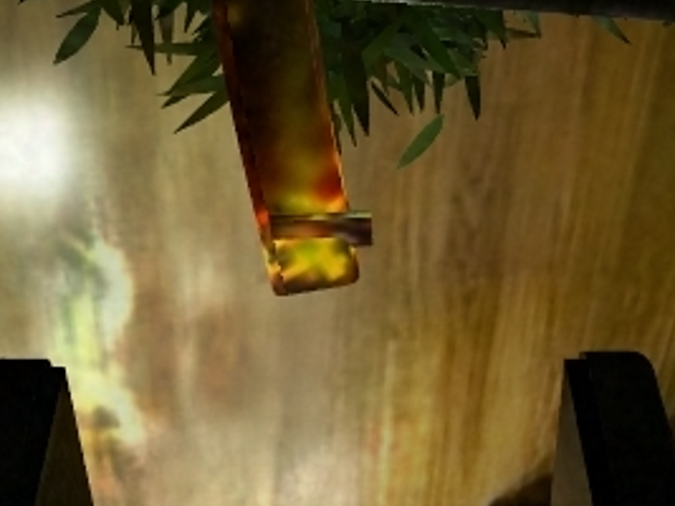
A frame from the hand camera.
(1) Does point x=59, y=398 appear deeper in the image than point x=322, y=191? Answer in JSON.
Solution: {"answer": false}
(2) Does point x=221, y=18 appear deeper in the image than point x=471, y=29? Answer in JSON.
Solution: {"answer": false}
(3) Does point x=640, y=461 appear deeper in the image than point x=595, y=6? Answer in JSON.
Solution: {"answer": false}
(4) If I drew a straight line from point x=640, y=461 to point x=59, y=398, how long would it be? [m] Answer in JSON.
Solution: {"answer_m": 0.05}
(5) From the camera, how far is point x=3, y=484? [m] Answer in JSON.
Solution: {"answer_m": 0.11}
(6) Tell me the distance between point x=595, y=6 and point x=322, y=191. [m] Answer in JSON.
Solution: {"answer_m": 0.03}
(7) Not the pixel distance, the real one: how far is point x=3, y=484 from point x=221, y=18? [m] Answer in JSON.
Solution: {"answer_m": 0.05}
